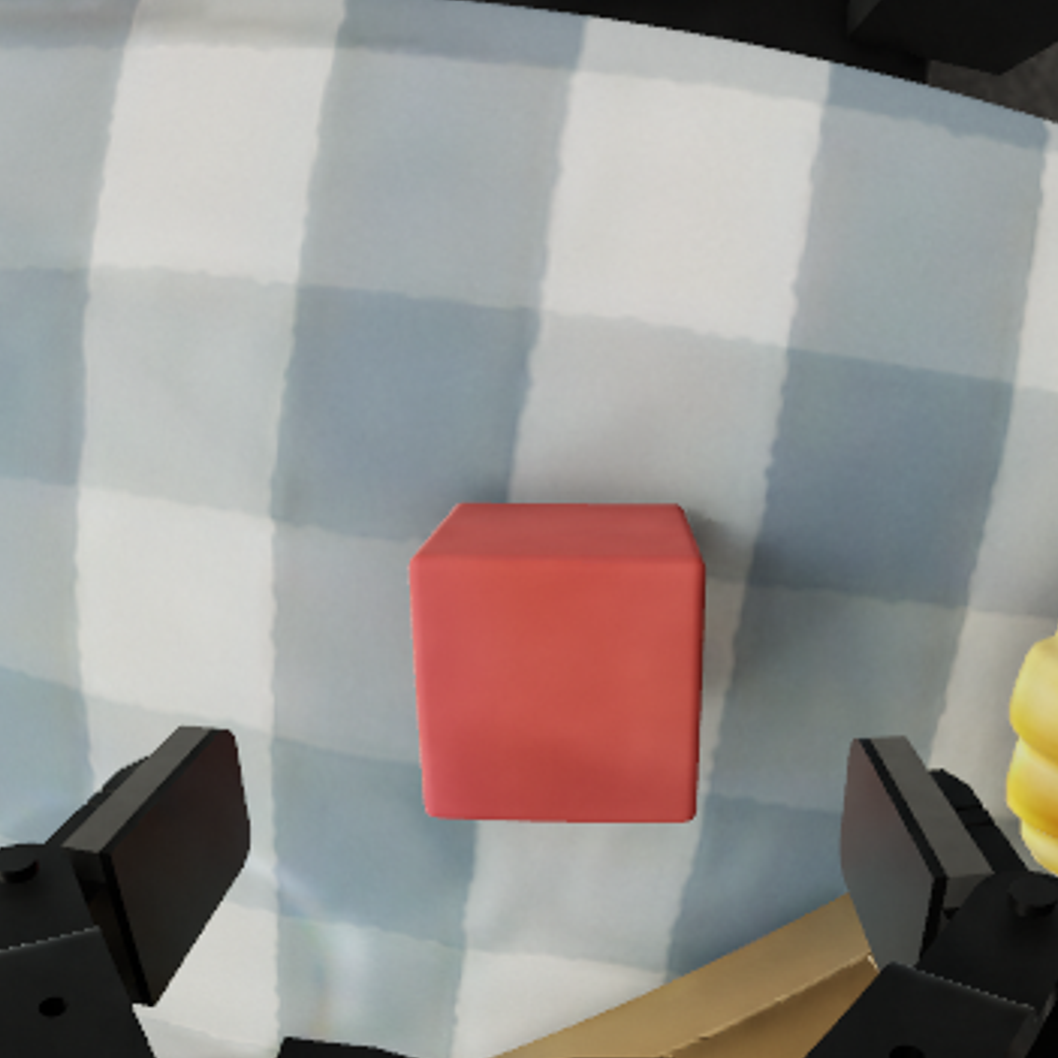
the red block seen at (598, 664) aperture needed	5 cm
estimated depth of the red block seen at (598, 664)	16 cm
